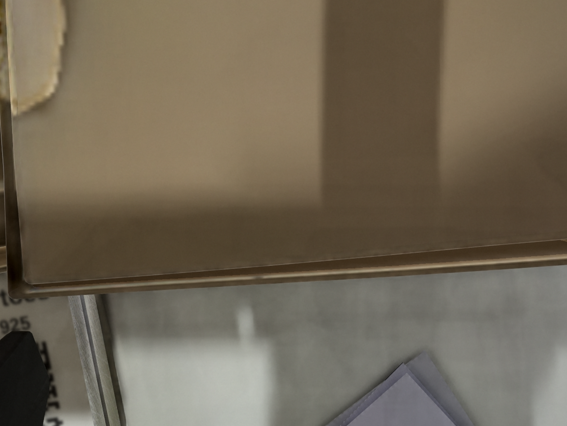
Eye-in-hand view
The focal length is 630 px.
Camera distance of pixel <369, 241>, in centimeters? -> 7.9cm.
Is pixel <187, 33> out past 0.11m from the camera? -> No.
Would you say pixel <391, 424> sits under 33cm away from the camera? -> Yes.
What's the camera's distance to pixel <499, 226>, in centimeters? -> 8.0cm.
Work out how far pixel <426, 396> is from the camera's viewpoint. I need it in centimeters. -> 14.5cm.
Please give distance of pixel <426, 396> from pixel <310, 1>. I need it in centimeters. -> 10.2cm.
